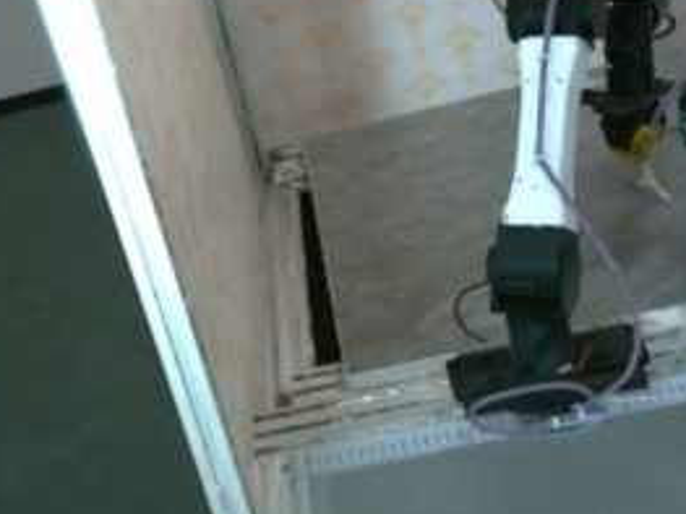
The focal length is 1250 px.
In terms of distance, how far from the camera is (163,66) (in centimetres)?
129.1

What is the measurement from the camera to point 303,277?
5.716 feet

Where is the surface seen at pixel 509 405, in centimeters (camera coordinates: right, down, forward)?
(16.5, 15.0, 130.6)

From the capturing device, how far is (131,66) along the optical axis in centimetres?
109.3

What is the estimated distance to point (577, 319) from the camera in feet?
4.692

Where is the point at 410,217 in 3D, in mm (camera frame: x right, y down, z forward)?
(88, -54, 1720)

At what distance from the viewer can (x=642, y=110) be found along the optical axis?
5.181 feet

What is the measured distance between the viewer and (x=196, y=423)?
985 mm

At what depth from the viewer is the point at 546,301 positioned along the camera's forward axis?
1.299 metres

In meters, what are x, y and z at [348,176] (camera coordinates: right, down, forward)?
(0.005, -0.121, 1.877)

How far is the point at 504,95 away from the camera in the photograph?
6.600 ft

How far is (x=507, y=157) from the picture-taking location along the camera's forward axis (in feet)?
5.961
